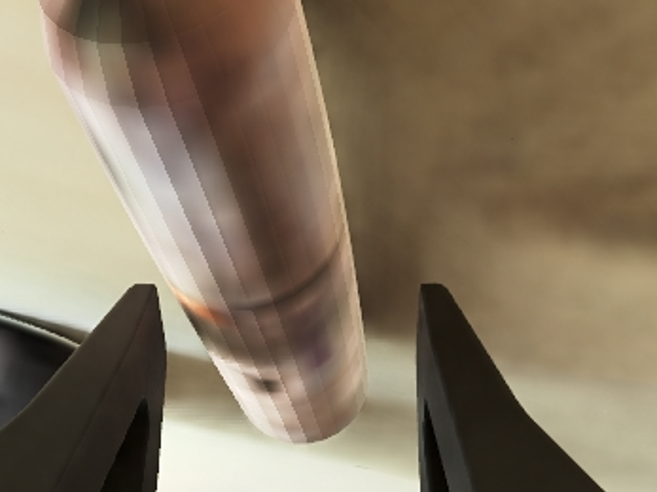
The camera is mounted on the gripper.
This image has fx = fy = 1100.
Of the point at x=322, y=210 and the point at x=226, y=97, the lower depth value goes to the point at x=226, y=97.
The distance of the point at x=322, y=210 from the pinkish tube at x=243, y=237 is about 0.4 inches.
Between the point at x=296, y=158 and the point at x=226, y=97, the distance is 0.5 inches.
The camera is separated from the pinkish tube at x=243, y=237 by 4.3 inches.
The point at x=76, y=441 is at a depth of 4.2 inches.
